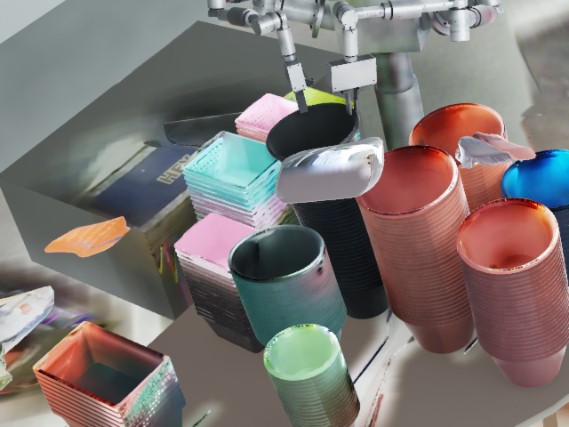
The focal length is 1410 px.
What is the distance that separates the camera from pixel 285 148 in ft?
14.52

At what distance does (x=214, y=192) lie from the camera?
4.57 m

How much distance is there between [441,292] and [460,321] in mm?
168

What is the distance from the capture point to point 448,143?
4510 mm

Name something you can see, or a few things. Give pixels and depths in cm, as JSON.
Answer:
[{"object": "green pot", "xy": [319, 342], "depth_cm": 409.5}, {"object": "reddish pot", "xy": [408, 185], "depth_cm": 427.9}]

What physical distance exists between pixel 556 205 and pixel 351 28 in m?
0.86

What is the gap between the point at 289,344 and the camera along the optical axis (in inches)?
161.68

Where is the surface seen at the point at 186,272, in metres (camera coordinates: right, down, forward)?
(-0.321, 0.193, 4.601)

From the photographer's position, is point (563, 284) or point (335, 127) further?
point (335, 127)

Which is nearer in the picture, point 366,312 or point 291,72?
point 291,72

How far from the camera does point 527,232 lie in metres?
4.11

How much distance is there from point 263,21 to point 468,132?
0.76 metres

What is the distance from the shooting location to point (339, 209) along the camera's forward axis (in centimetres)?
432.5

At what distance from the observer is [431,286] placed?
419.4 cm

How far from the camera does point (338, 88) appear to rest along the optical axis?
426.9cm

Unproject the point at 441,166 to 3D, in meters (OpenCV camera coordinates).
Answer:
(0.468, -0.139, 4.189)

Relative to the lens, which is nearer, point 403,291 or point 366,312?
point 403,291

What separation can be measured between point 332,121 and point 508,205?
663mm
